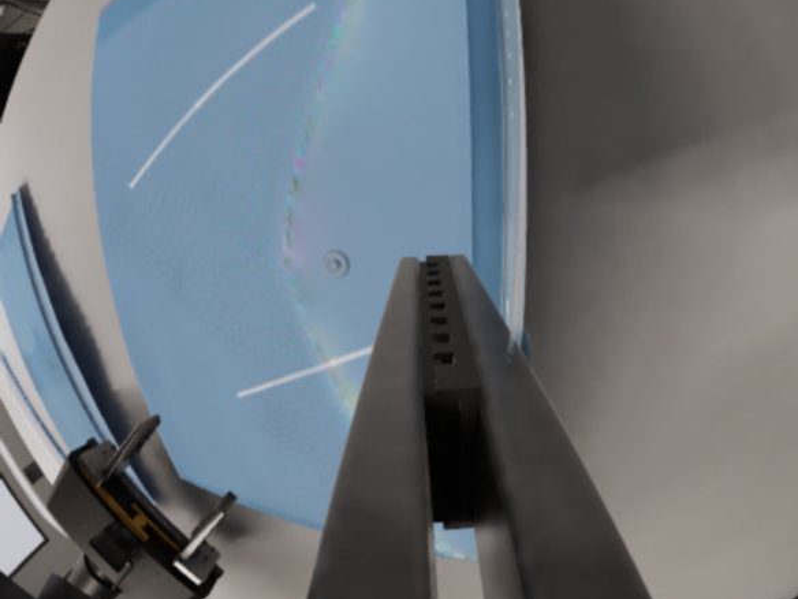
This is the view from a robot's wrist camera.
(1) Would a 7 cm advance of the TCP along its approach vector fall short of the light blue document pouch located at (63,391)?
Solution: Yes
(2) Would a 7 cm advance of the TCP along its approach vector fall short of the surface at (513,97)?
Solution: No
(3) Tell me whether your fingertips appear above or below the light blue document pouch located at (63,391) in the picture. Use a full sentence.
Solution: In the picture, the fingertips are above the light blue document pouch located at (63,391).
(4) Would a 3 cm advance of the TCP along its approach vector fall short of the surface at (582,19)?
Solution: Yes
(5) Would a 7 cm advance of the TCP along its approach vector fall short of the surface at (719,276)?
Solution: No
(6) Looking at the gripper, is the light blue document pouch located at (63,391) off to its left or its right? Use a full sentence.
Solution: Relative to the end effector, the light blue document pouch located at (63,391) falls on the left.
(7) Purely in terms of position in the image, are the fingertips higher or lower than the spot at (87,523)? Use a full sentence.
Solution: In the image, the fingertips appear higher than the spot at (87,523).
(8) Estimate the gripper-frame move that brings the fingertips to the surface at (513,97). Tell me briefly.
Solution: Move 2.6 cm right, 4.6 cm up and 5.2 cm forward.
